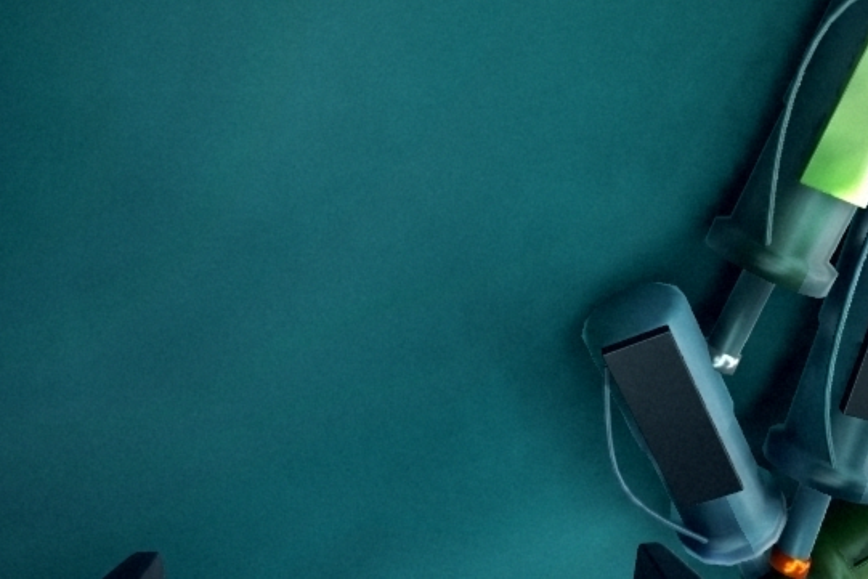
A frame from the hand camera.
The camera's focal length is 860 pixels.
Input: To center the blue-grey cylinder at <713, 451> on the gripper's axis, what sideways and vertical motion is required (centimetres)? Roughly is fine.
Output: The gripper should go 7 cm to the right and 4 cm down.
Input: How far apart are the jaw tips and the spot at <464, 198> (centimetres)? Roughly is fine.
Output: Close to 10 cm.
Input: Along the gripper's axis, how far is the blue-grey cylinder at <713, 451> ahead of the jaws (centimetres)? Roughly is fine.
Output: 8 cm forward.
